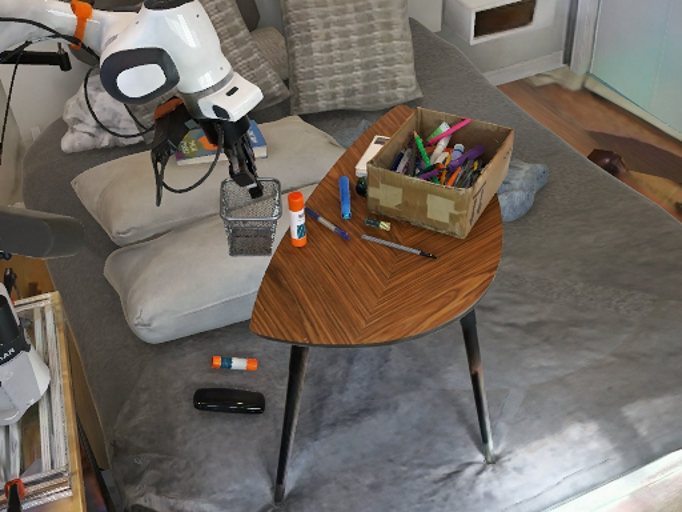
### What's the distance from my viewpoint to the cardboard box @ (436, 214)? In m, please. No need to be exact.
Approx. 1.4 meters.

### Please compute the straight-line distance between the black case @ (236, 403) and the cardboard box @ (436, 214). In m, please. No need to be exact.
Approx. 0.6 meters.

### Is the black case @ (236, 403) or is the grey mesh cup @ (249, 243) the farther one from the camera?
The black case.

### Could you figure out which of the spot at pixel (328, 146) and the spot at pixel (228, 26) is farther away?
The spot at pixel (228, 26).

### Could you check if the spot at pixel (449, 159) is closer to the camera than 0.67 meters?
No.

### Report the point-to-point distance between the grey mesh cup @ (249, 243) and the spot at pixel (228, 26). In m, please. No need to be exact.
Approx. 1.4 meters.

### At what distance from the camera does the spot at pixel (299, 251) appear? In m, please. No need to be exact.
Approx. 1.4 meters.

